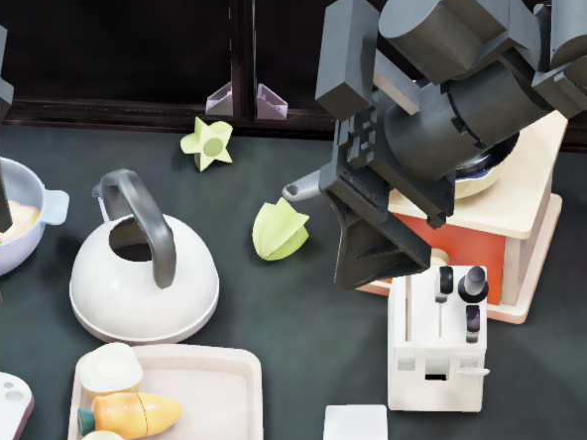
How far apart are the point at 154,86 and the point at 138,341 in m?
0.291

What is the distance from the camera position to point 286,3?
80.45 inches

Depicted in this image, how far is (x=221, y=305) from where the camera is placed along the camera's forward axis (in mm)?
1977

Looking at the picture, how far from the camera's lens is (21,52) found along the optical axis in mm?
2105

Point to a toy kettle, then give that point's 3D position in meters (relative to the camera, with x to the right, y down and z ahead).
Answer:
(164,271), at (-0.103, 0.041, 1.893)

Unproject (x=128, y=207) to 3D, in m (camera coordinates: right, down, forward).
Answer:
(-0.135, -0.010, 1.956)

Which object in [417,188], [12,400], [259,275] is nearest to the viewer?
[417,188]

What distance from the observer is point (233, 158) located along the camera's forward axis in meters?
2.102

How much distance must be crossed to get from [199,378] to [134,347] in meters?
0.059

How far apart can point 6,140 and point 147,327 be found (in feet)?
0.937

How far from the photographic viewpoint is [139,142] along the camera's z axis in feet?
6.946

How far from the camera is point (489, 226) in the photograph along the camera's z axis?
1.889m

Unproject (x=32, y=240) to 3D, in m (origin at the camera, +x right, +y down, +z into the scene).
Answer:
(-0.216, 0.017, 1.972)

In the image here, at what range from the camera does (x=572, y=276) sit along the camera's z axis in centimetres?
199.9

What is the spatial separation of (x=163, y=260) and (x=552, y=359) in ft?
1.075

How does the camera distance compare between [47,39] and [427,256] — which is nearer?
[427,256]

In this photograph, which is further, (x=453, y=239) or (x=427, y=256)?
(x=453, y=239)

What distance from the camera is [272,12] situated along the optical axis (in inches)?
80.77
